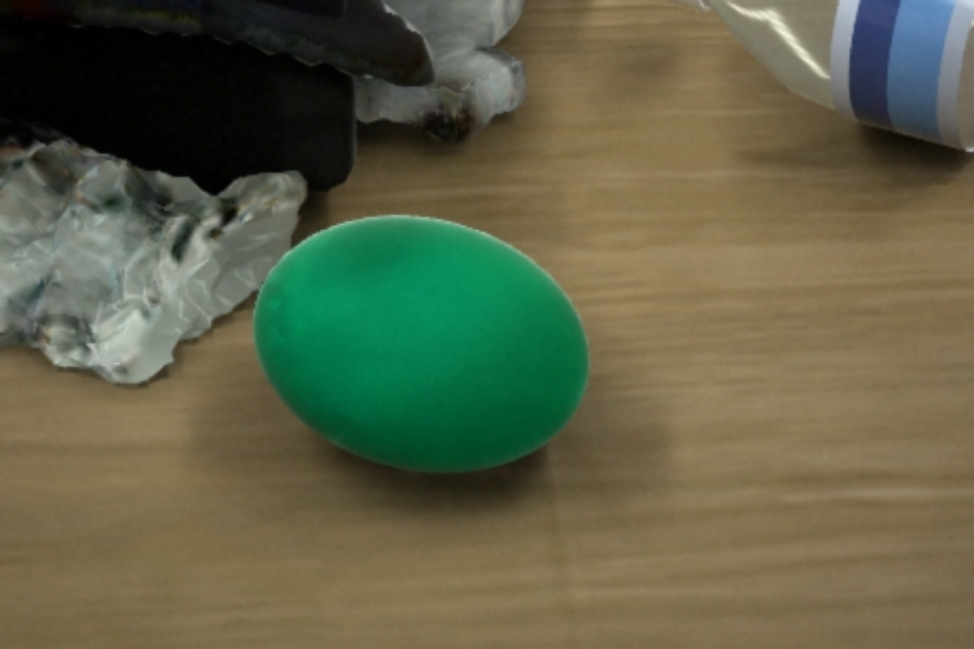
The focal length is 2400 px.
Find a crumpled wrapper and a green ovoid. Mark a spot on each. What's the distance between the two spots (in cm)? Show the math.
Crumpled wrapper: pixel (117, 277), depth ≈ 54.5 cm
Green ovoid: pixel (388, 348), depth ≈ 48.4 cm
Gap across the image ≈ 6.6 cm
Depth gap = 54.5 - 48.4 = 6.1 cm
Distance = √(gap across the image² + depth gap²) = √(6.6² + 6.1²) = 9.0 cm
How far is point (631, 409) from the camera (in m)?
0.527
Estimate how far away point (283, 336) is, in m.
0.498
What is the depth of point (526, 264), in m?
0.502
